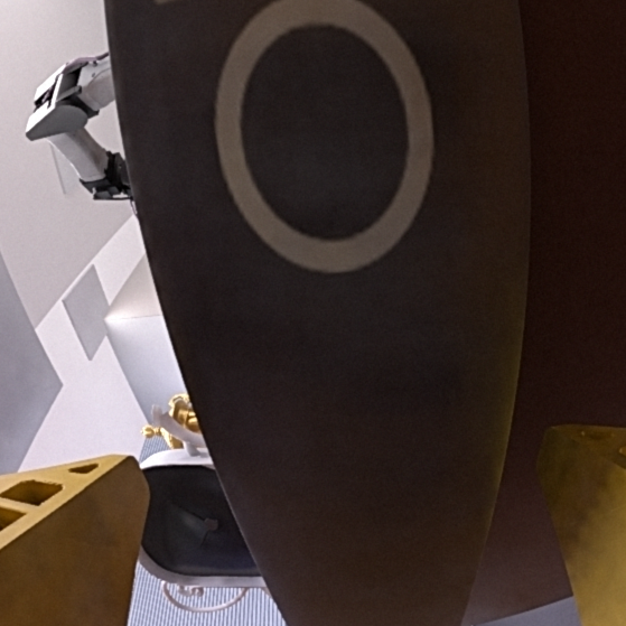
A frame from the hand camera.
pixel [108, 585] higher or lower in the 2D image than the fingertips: lower
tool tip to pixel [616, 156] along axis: 2.6 centimeters
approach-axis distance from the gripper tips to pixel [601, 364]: 4.1 centimeters
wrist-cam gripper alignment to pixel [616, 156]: 7.1 centimeters to the right / 6.9 centimeters up
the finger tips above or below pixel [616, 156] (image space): below
